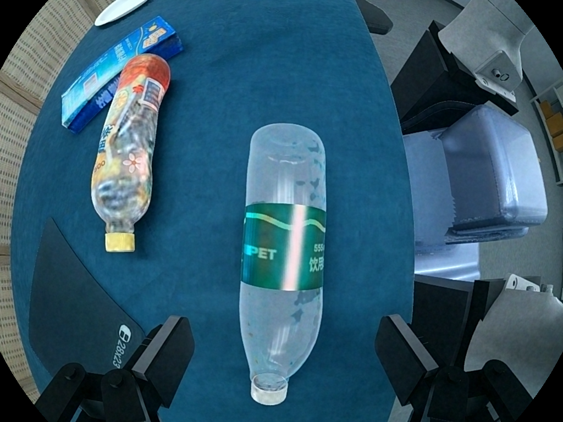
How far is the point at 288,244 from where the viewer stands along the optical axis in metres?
0.13

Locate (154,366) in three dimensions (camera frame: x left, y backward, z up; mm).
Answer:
(41, -49, -50)

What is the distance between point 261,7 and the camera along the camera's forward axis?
0.845 feet

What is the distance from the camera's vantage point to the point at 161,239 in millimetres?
194

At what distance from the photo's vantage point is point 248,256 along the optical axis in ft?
0.47

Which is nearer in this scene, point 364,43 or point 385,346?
point 385,346

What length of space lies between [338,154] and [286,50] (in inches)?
6.60

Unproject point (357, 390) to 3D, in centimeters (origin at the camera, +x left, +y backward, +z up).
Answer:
(-8.3, -16.9, -19.7)

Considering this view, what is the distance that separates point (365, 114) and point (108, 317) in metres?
0.38

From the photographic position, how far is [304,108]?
0.719ft

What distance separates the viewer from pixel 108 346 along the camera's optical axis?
0.17m

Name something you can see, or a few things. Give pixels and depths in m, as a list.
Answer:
- blue box (82,105): 0.189 m
- clear water bottle (295,182): 0.141 m
- drink bottle (126,137): 0.152 m

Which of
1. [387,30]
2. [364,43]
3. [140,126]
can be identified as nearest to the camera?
[140,126]

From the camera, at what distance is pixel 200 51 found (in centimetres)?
23.6

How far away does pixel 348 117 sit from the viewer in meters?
0.22

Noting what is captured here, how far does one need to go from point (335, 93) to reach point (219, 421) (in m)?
0.41

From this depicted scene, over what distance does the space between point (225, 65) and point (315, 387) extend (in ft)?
1.28

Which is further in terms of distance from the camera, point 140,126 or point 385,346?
point 140,126
